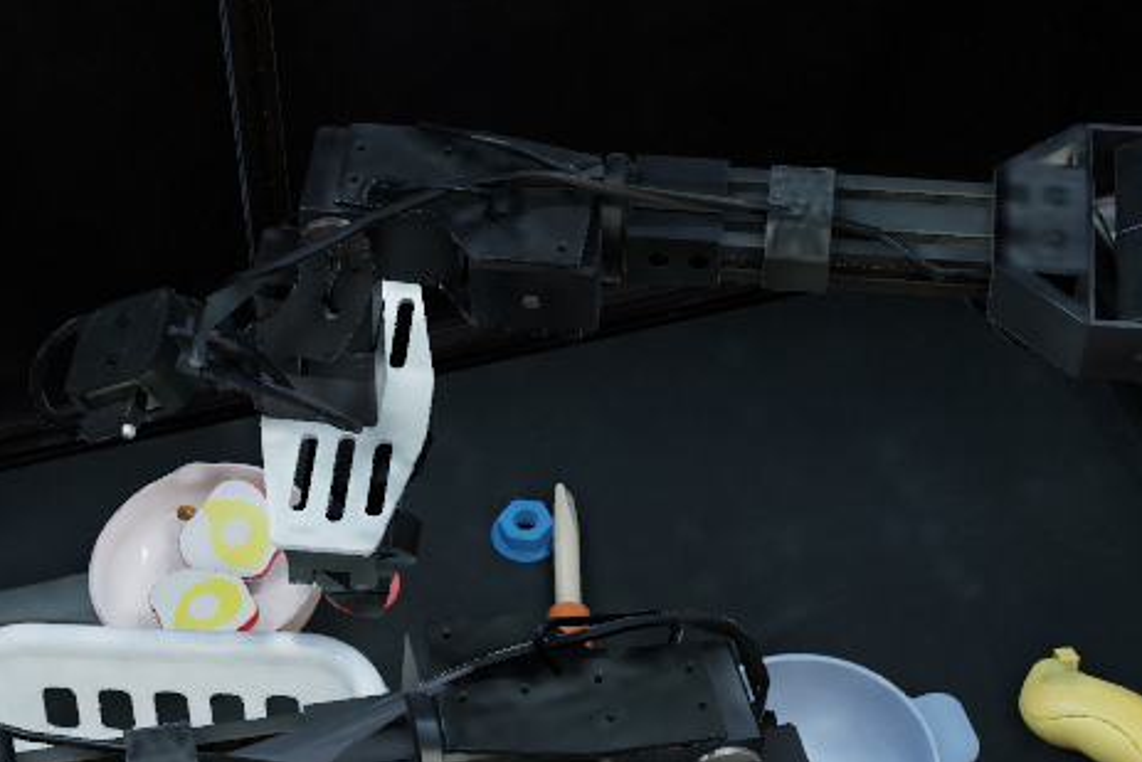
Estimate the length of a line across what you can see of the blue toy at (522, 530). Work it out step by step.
Physical size ≈ 3.1 cm
Edges: (522, 500), (522, 562)
Size in the image = 562 − 500 = 62 px
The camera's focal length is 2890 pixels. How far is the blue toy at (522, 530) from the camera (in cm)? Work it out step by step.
Distance = focal length × physical size / size in the image = 2890 × 3.1 / 62 = 144.5 cm
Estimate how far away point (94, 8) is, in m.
1.304
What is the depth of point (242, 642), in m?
1.254
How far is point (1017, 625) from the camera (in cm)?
139.1
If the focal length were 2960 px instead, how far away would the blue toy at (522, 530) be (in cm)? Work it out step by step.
Distance = focal length × physical size / size in the image = 2960 × 3.1 / 62 = 148.0 cm
